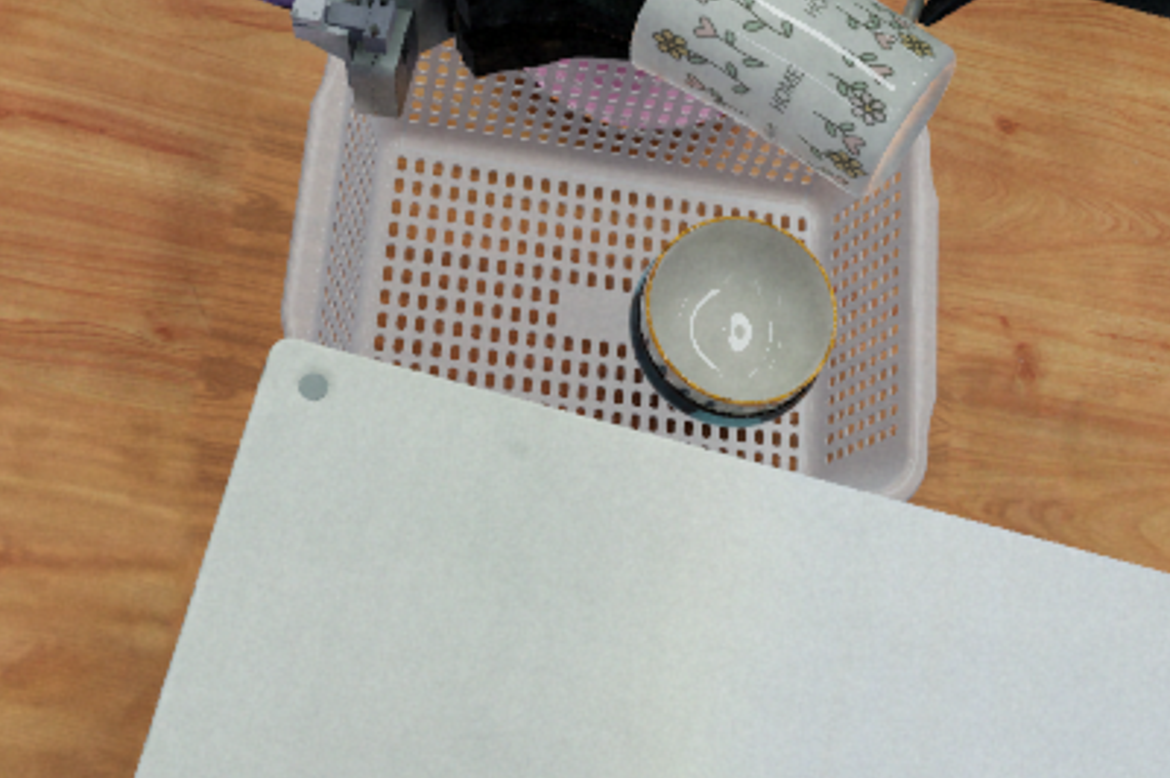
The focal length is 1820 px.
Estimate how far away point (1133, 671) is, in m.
0.729
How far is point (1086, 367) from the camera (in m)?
1.171
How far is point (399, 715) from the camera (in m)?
0.645
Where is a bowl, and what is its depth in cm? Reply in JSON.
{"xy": [697, 408], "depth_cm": 101.5}
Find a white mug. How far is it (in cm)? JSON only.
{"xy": [826, 95], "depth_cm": 76.0}
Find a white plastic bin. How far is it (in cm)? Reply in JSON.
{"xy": [595, 317], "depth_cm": 108.3}
